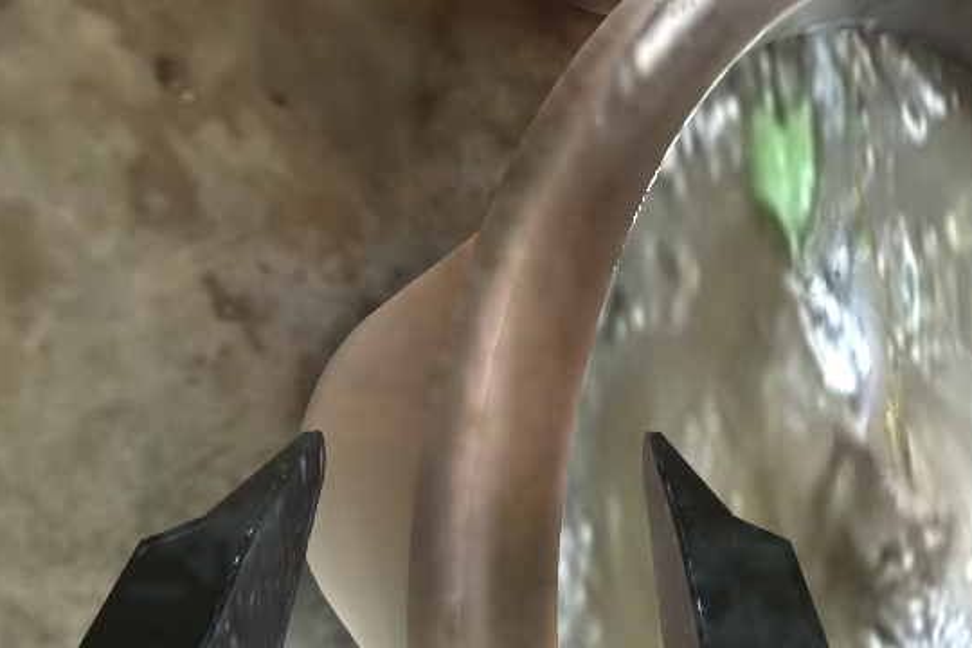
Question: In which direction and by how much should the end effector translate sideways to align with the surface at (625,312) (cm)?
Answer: right 2.3

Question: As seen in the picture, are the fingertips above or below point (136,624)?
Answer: above

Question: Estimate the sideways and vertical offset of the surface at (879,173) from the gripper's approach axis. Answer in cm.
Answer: right 8.4, up 1.1

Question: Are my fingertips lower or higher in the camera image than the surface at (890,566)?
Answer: higher

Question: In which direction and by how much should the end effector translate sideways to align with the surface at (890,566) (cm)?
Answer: right 8.2

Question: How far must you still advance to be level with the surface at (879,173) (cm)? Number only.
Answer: 9.4

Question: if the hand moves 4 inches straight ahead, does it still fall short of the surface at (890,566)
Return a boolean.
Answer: false

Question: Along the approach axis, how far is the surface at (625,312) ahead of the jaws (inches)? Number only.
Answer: 1.6

